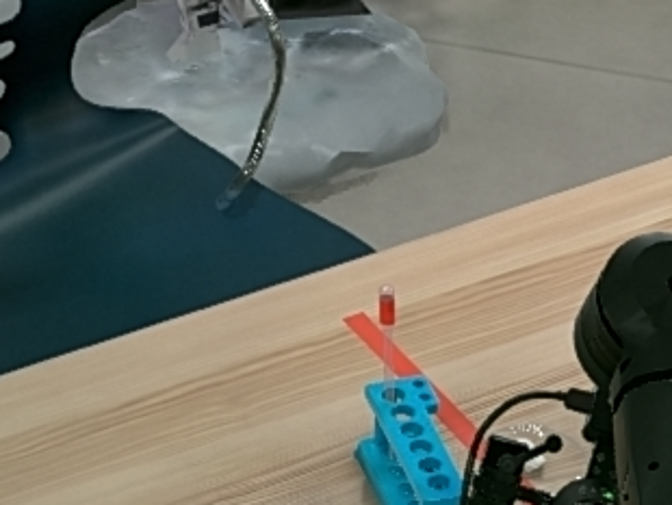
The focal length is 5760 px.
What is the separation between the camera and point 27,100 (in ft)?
17.136

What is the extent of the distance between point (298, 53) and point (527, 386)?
1.627 meters

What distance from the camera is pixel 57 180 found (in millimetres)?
5250

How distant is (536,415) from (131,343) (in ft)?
1.071

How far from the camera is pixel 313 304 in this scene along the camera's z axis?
15.046ft

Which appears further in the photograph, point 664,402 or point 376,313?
point 376,313

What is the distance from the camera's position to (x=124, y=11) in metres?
6.181

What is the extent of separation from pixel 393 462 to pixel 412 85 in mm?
1711

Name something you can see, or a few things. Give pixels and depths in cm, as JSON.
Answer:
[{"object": "blue test tube rack", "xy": [419, 501], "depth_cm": 428.2}]

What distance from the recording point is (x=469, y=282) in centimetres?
461.7

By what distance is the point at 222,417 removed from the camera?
175.71 inches

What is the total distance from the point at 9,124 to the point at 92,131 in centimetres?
8.8

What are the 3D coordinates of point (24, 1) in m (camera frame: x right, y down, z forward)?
(-0.277, -0.224, 5.137)

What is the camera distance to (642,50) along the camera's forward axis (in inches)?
245.94

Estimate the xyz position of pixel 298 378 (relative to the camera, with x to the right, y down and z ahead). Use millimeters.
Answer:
(-30, 98, 4507)

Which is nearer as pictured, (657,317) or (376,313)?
(657,317)

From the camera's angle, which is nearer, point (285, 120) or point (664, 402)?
point (664, 402)

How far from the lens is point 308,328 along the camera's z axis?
4560 mm
